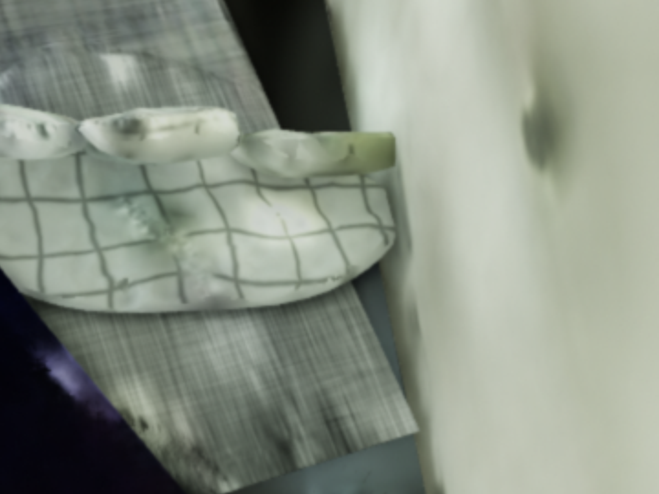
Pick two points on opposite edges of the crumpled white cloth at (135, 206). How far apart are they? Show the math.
Physical size ≈ 12.7 cm
Opposite edges: (132, 312), (138, 108)
Apparent size = √((138 - 132)² + (312 - 108)²) = 204 px
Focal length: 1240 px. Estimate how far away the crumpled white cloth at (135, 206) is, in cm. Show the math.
Distance from the camera = focal length · physical size / apparent size = 1240 · 12.7 / 204 = 77.2 cm
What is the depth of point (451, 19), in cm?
72.1
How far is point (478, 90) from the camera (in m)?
0.68
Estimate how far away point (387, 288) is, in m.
0.88
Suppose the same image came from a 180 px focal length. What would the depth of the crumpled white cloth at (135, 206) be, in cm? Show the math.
Distance from the camera = focal length · physical size / apparent size = 180 · 12.7 / 204 = 11.2 cm
